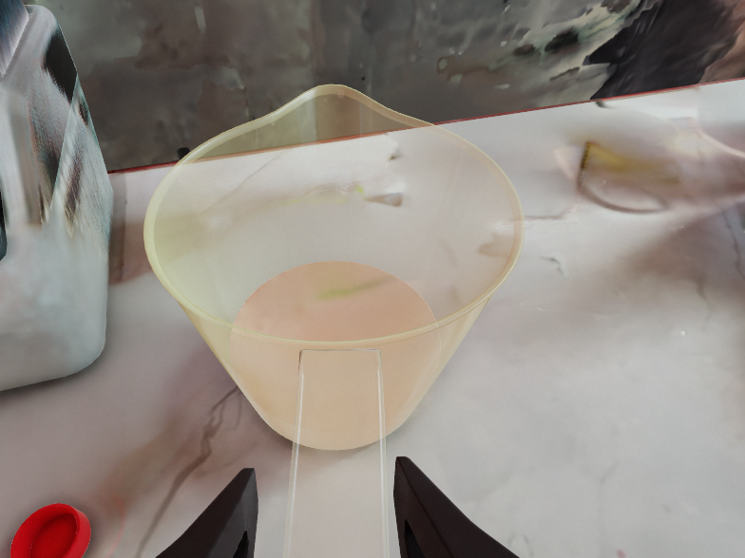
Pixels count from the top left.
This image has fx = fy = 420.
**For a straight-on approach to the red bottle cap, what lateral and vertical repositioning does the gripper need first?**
left by 13.5 cm / down by 9.9 cm

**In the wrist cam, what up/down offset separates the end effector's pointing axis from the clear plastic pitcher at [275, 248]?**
up by 2.2 cm

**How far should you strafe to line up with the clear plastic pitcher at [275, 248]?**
left by 2.9 cm

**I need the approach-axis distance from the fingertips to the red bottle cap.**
5.6 cm

